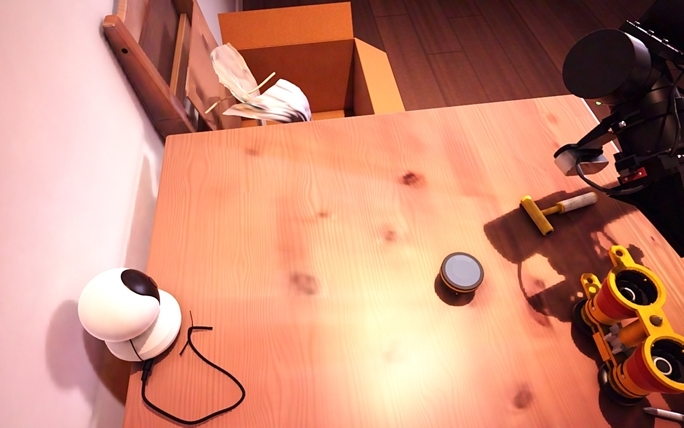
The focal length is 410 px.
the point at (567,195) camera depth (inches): 23.9
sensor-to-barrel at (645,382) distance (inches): 15.4
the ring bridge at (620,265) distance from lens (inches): 17.1
